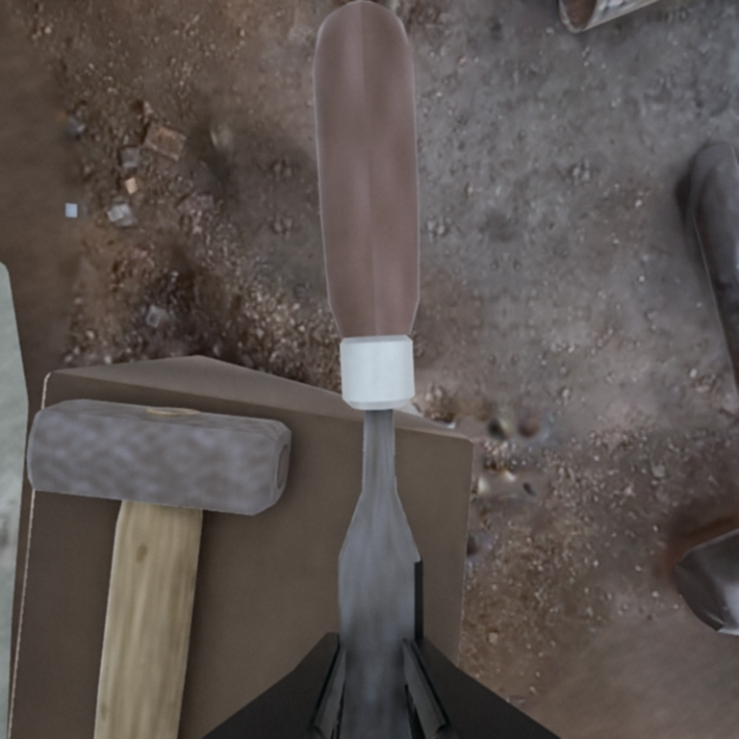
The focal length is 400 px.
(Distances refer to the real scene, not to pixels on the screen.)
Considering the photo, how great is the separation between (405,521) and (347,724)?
0.201 ft

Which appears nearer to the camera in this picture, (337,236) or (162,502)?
(337,236)

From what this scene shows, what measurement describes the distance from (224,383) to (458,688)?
18.5cm

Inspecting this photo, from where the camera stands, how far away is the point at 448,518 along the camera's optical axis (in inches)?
7.30

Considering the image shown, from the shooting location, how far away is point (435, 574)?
0.18 metres

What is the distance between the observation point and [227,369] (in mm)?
266

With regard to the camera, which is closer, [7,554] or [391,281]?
[391,281]

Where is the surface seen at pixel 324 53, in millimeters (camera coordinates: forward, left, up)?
(100, 11, 80)

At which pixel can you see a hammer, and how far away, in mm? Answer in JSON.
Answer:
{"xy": [162, 496], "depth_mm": 158}

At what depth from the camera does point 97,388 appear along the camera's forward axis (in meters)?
0.20

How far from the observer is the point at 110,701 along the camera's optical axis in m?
0.16

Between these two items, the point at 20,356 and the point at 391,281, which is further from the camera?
the point at 20,356

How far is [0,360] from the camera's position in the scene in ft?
0.95

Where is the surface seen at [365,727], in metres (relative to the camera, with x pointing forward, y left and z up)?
(0.114, 0.001, -0.104)

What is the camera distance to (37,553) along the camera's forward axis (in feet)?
0.64

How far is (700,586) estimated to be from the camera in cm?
30.1

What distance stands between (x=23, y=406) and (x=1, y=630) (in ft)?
0.55

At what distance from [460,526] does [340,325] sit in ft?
0.41
